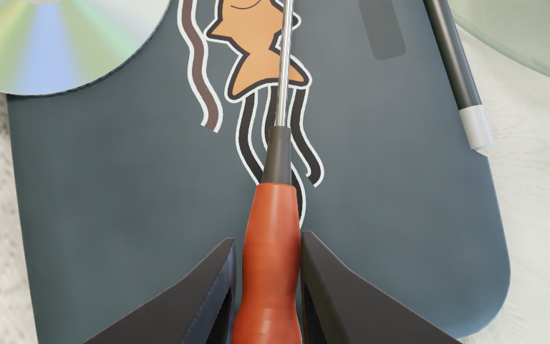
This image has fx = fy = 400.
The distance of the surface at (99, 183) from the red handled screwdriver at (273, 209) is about 88 mm.
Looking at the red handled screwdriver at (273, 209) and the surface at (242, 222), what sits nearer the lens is the red handled screwdriver at (273, 209).
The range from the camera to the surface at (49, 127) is 172 mm.
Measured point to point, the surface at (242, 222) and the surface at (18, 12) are 139 mm apart.
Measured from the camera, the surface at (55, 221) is 164 mm away.
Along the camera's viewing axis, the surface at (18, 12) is 181 mm out.
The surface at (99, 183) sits 166 mm from the camera.
